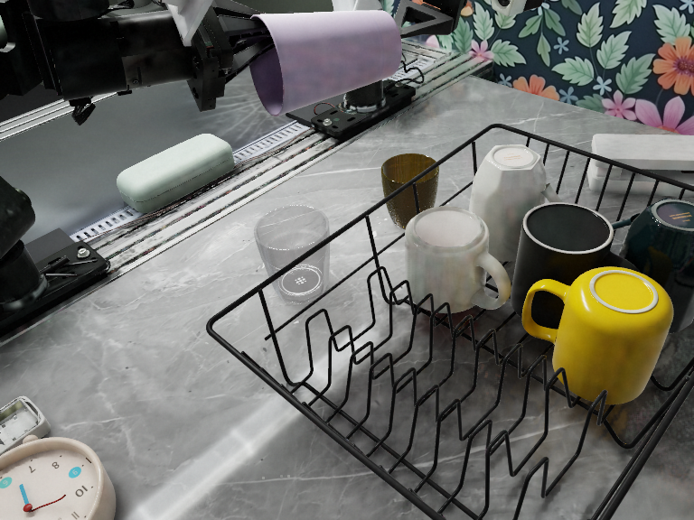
| farther from viewpoint the green glasses case @ (x=171, y=164) vs the yellow cup @ (x=606, y=327) | the green glasses case |
| farther from viewpoint the white cup @ (x=460, y=239) vs the black dish rack @ (x=626, y=483) | the white cup |
| farther from viewpoint the purple cup @ (x=342, y=46) vs the spot at pixel (x=70, y=350) | the spot at pixel (x=70, y=350) |
| farther from viewpoint the spot at pixel (x=146, y=32) vs the spot at pixel (x=14, y=195) | the spot at pixel (x=14, y=195) |
| farther from viewpoint the spot at pixel (x=578, y=5) vs the spot at pixel (x=617, y=268) | the spot at pixel (x=578, y=5) |
| point-to-point distance the black dish rack @ (x=626, y=483)–the spot at pixel (x=552, y=71) | 0.896 m |
